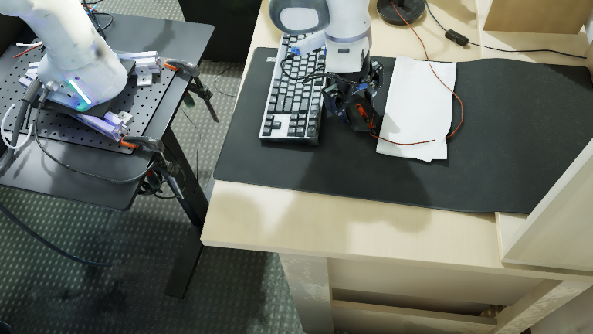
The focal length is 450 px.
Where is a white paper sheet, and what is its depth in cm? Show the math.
Pixel: (422, 93)
Opposite edges: (386, 104), (451, 113)
Apparent span = sqrt((451 - 386)**2 + (113 - 104)**2) = 66 px
Actual span ~ 14.4 cm
Depth = focal length * actual span / apparent span = 450 * 14.4 / 66 = 98.2 cm
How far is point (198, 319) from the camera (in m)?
1.586
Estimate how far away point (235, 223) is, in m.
0.913
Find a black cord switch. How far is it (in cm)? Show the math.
Pixel: (449, 33)
Opposite edges: (445, 31), (467, 43)
Apparent span = sqrt((467 - 445)**2 + (43 - 31)**2) = 25 px
Actual span ~ 6.2 cm
Depth = focal length * actual span / apparent span = 450 * 6.2 / 25 = 111.6 cm
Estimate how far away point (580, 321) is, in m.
1.085
